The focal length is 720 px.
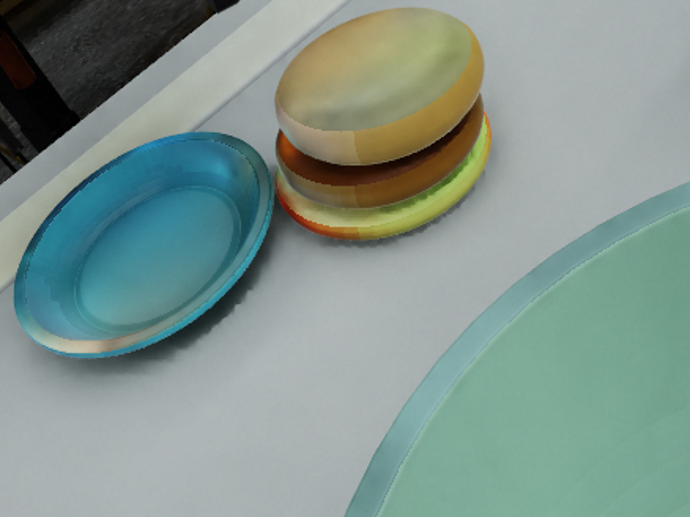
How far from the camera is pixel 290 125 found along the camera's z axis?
0.213 metres

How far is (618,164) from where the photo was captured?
0.225 metres

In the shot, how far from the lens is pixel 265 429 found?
7.85 inches

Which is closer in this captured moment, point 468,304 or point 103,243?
point 468,304

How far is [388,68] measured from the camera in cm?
21.3

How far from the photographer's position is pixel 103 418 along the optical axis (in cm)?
21.6

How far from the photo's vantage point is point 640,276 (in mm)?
113

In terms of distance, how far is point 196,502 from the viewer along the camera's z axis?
7.52 inches

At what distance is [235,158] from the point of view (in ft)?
0.837

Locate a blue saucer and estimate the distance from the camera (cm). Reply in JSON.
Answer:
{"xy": [98, 257], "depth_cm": 25.7}

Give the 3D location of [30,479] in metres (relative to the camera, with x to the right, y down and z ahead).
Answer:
(-0.095, 0.067, 0.209)

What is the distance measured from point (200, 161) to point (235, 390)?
0.317 ft

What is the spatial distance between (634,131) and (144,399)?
0.172 m

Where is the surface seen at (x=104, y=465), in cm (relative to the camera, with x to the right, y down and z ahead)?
(-7.1, 6.1, 20.5)

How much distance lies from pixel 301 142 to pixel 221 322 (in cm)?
6.3

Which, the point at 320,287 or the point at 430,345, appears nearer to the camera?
the point at 430,345

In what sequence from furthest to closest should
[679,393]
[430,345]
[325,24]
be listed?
[325,24], [430,345], [679,393]
